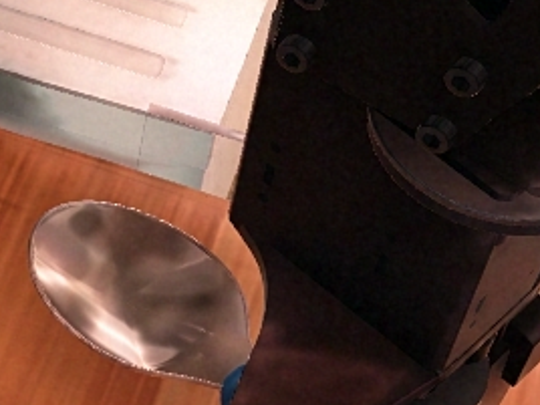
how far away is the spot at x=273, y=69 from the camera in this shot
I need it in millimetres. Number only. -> 274
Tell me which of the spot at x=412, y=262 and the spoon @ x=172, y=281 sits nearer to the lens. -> spot at x=412, y=262
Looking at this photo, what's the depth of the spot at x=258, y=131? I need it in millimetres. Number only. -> 284
